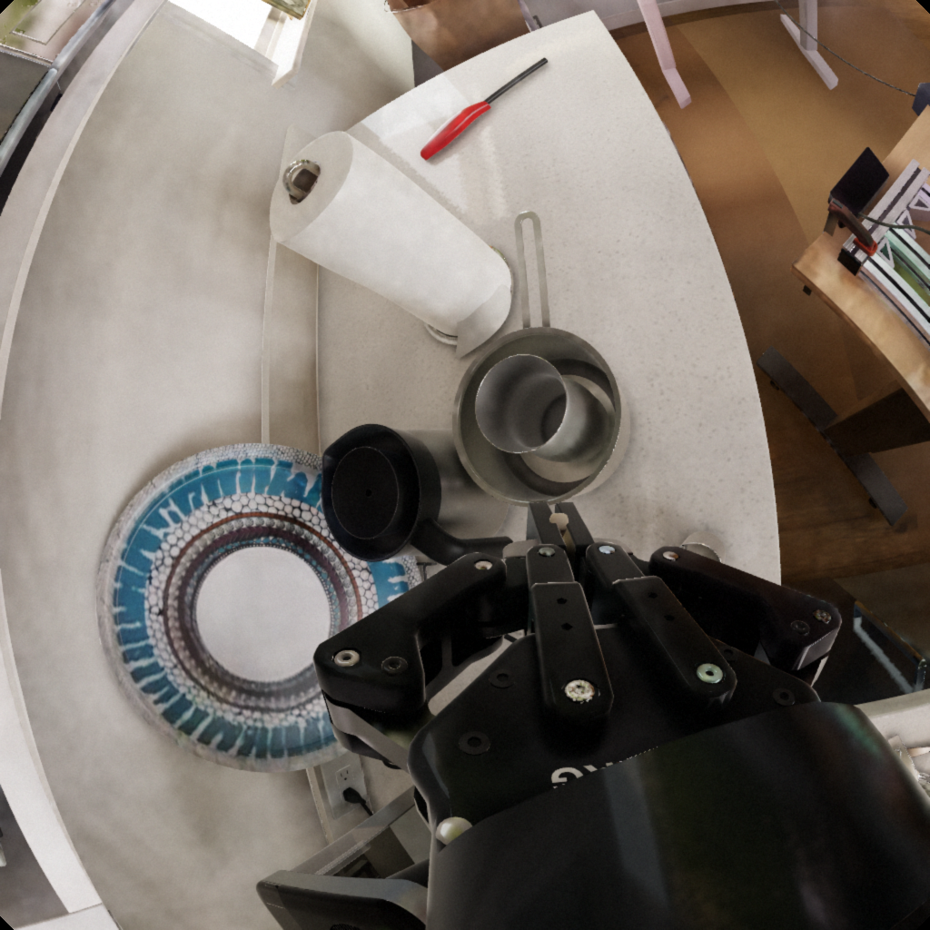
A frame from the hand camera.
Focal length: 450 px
how much up/down does the arm need to go, in the gripper's own frame, to face the silver steel cup at <521, 392> straight on
(in centimeters) Go 1.0 centimetres up.
Is the white paper towel roll at <395, 222> less than 70 centimetres away from the gripper tips or not? yep
find the forward offset of the silver steel cup at <521, 392> from the fingertips along the approach axis
(in centimeters) Close to 28.5 centimetres.
